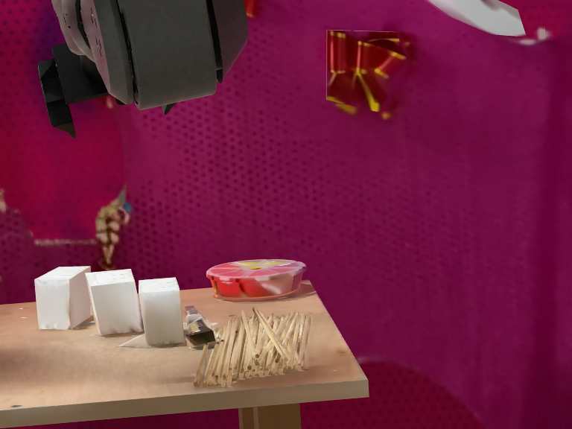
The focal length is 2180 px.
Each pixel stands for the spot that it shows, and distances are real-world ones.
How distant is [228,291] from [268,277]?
49mm

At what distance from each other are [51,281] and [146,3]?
831mm

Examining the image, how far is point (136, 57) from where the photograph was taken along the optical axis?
58.16 inches

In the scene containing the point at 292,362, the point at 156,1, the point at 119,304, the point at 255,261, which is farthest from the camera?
the point at 255,261

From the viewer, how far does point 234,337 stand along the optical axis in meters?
2.120

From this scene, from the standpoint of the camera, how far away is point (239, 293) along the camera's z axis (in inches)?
92.22

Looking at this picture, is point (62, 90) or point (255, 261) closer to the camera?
point (62, 90)

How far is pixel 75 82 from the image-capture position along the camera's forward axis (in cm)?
204.4

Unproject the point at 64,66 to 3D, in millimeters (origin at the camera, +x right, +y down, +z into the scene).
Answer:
(-208, -139, 2053)

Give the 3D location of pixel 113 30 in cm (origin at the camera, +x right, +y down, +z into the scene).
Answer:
(-11.7, -12.4, 147.7)

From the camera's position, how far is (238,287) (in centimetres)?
233.9

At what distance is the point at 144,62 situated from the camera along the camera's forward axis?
148.1 centimetres

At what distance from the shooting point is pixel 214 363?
2.025 meters

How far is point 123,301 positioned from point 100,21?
2.499 ft

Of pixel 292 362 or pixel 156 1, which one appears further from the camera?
pixel 292 362

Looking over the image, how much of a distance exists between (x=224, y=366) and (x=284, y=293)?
36.4cm

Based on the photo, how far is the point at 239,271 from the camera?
2.370m
